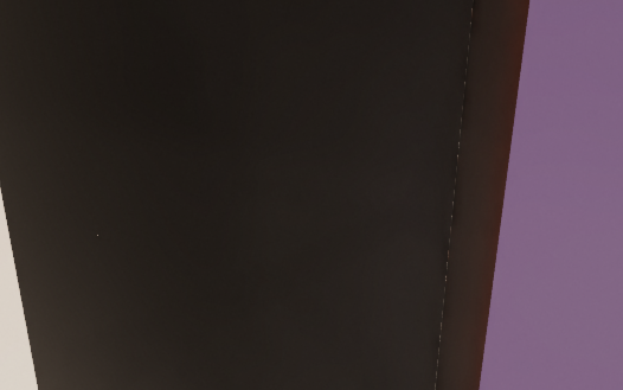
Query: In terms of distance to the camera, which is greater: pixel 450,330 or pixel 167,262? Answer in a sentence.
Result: Of pixel 450,330 and pixel 167,262, the more remote from the camera is pixel 167,262.
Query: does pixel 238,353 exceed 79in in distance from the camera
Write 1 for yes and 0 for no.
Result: 0
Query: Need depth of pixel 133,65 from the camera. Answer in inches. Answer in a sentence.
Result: By my estimate, pixel 133,65 is 44.9in from the camera.
